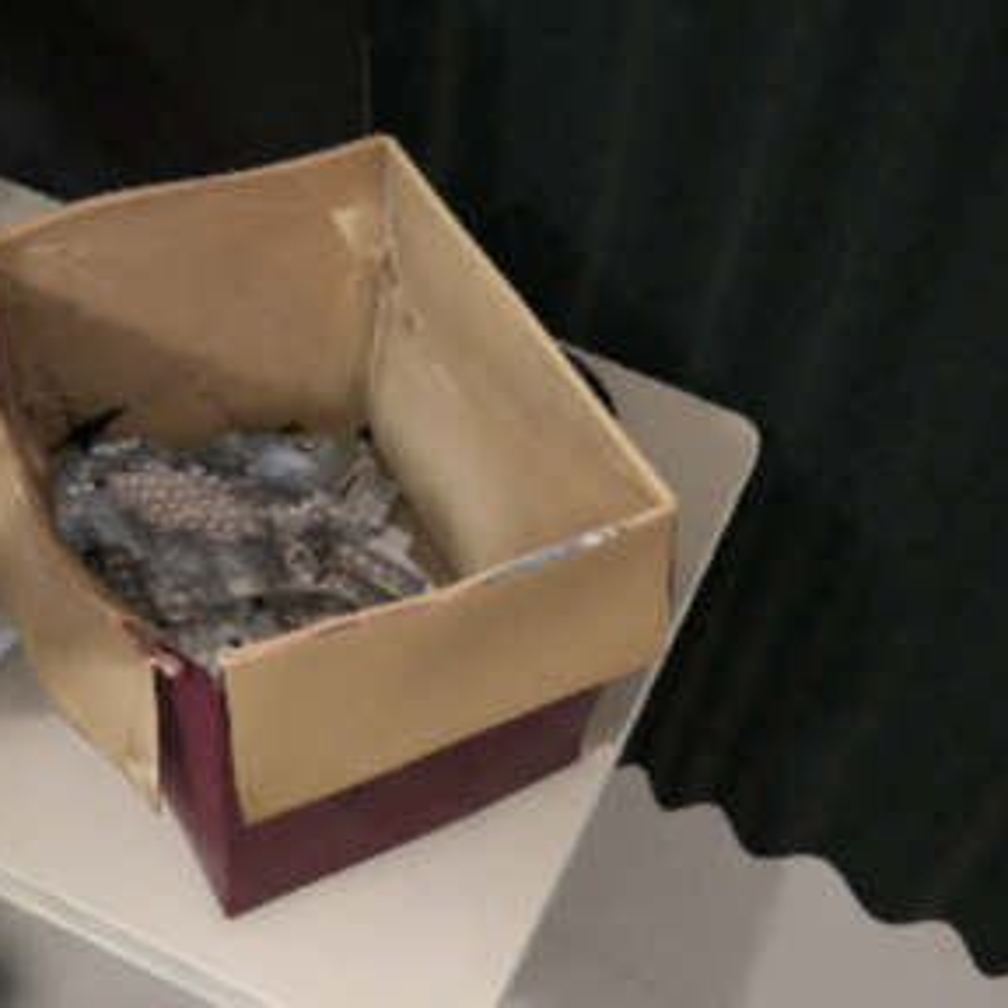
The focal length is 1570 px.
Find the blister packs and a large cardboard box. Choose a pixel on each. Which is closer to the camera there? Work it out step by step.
Blister packs: pixel (302, 505), depth ≈ 121.5 cm
Large cardboard box: pixel (292, 789), depth ≈ 87.3 cm
Compare the depths: 87.3 < 121.5
Closer: large cardboard box
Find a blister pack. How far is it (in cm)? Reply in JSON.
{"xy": [141, 540], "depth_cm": 108.7}
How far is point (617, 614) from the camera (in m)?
0.947
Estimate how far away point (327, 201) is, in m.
1.121
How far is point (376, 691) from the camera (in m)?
0.868
